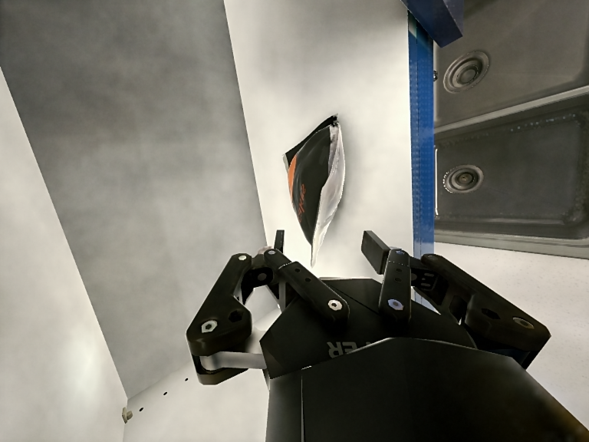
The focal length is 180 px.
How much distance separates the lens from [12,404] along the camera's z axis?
123mm

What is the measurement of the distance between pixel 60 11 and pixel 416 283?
1.717 ft

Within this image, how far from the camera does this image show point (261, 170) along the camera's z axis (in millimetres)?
400

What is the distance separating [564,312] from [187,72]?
112.8 cm

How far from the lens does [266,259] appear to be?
0.376ft

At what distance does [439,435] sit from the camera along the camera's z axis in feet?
0.089

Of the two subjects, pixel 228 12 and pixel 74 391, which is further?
pixel 228 12

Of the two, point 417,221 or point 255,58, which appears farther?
point 255,58

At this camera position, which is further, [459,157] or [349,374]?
[459,157]

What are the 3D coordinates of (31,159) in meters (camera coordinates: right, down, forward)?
(-0.330, -0.078, 0.228)

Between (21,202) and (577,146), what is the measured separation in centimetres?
115.1

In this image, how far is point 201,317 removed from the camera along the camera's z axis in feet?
0.238

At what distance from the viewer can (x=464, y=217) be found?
0.732m

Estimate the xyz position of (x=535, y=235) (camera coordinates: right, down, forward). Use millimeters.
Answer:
(713, 44, 536)

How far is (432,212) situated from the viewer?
0.227 meters

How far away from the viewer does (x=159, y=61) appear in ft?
1.015

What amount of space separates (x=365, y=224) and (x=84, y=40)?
0.468 meters
